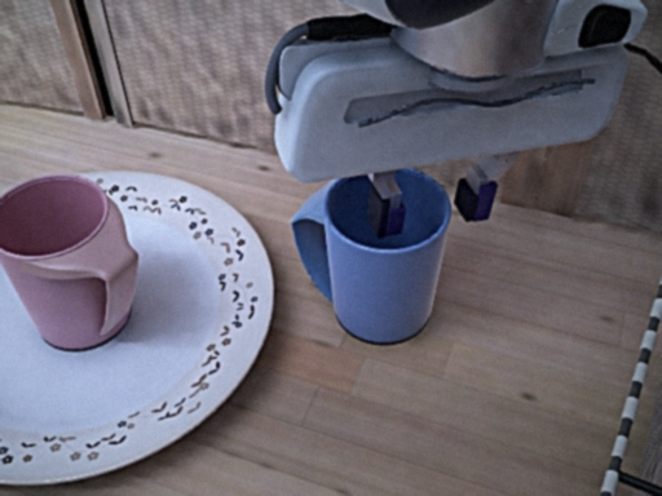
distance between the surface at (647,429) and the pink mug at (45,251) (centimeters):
41.4
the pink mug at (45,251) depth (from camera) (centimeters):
55.2
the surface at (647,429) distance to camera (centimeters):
50.3
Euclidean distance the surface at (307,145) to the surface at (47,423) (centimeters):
24.8
